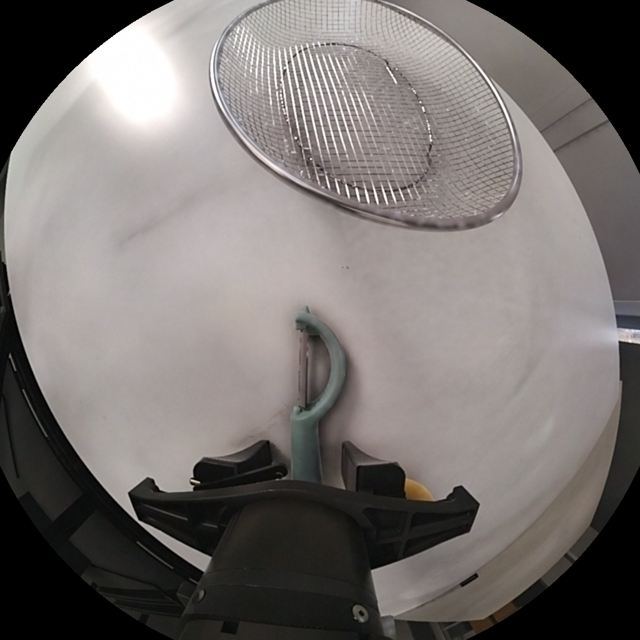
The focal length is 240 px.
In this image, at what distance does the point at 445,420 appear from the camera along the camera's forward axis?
0.169 m

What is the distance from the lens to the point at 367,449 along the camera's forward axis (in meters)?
0.165

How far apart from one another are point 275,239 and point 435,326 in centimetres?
12.9

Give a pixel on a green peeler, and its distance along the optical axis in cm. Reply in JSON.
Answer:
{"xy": [304, 437], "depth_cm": 14.2}

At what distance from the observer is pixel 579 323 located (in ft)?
0.597

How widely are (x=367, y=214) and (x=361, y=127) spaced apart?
134 mm

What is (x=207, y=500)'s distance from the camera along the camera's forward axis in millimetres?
69

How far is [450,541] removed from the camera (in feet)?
0.596

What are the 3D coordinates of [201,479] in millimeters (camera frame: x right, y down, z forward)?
(-58, 78, 91)

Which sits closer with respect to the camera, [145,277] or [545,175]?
[145,277]

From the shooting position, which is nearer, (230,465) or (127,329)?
(230,465)

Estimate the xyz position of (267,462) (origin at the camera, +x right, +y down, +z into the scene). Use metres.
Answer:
(-0.036, 0.099, 0.146)

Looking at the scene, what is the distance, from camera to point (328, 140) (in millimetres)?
153

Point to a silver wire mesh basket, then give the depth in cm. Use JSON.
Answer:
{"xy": [255, 152], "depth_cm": 8.6}

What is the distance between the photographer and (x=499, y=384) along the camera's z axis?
17.2cm

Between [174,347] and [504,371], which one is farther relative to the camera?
[504,371]

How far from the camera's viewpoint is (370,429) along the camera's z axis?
16.5 cm

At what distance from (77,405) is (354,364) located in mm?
274
